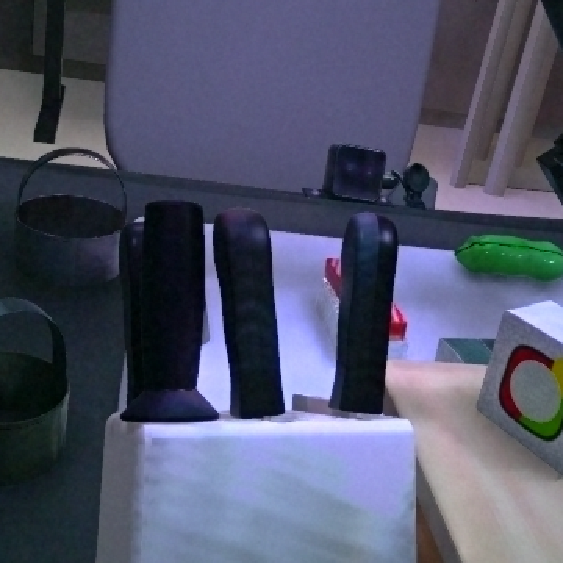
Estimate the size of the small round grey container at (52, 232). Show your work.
Real span ≈ 8.4 cm
Edges: (68, 286), (73, 147)
Apparent span = √((73 - 68)² + (286 - 147)²) = 139 px
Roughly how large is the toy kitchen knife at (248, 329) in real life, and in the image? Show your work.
Real span ≈ 5.3 cm
Edges: (238, 208), (256, 418)
Apparent span = √((256 - 238)² + (418 - 208)²) = 211 px
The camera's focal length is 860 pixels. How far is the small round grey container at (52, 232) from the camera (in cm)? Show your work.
Distance from the camera = focal length × real span / apparent span = 860 × 8.4 / 139 = 52.0 cm
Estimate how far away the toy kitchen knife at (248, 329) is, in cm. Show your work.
Distance from the camera = focal length × real span / apparent span = 860 × 5.3 / 211 = 21.6 cm
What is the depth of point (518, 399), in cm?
25.9
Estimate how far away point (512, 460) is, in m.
0.252
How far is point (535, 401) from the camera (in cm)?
25.4
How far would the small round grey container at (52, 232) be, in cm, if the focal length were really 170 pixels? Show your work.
Distance from the camera = focal length × real span / apparent span = 170 × 8.4 / 139 = 10.3 cm
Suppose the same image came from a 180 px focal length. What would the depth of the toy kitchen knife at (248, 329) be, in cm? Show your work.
Distance from the camera = focal length × real span / apparent span = 180 × 5.3 / 211 = 4.5 cm
